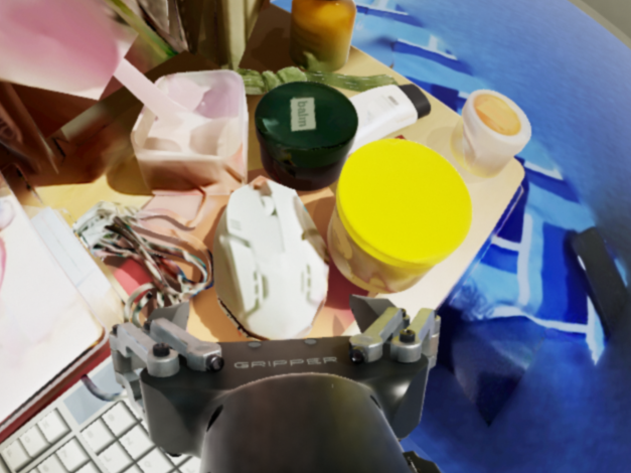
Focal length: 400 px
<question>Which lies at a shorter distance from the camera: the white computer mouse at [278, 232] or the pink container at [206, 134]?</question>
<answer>white computer mouse</answer>
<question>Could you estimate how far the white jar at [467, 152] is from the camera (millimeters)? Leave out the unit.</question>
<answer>353</answer>
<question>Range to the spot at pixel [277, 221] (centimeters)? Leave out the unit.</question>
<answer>27.3</answer>
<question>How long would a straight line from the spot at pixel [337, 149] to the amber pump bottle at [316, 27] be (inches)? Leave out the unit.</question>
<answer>6.1</answer>
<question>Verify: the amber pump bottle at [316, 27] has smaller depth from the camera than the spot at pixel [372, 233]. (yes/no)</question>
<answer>no</answer>
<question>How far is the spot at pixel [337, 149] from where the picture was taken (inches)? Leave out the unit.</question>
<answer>11.2</answer>
